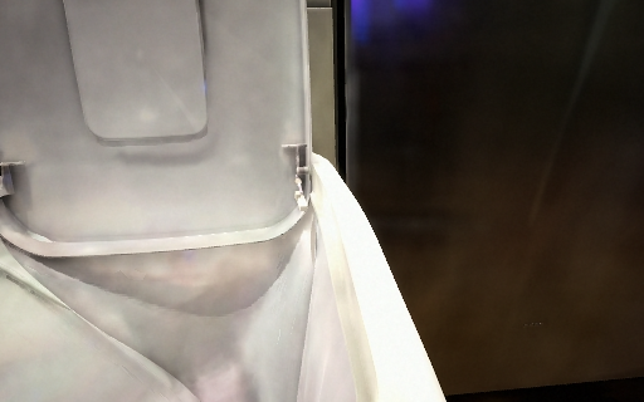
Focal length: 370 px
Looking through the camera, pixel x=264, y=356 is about 13.6in away.
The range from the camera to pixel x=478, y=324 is 23.5in.
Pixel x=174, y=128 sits 12.3in from the camera.
